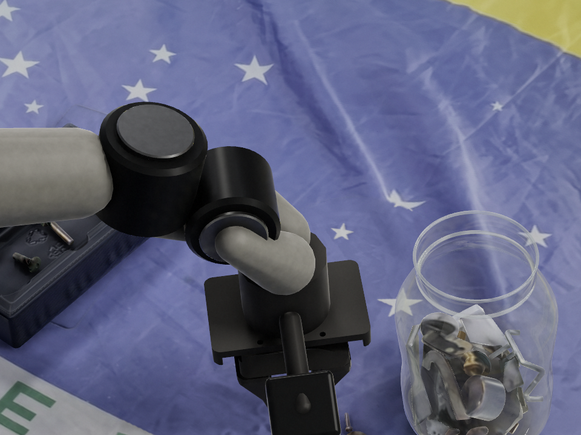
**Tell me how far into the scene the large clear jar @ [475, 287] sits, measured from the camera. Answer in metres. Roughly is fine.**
about 1.3 m

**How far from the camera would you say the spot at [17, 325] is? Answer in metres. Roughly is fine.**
about 1.4 m

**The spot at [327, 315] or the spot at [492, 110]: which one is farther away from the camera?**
the spot at [492, 110]

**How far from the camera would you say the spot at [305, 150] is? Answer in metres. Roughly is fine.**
about 1.5 m

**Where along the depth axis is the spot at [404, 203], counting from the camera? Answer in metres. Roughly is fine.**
about 1.5 m

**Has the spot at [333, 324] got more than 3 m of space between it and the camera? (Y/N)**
N

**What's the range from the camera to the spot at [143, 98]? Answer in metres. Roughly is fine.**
about 1.6 m

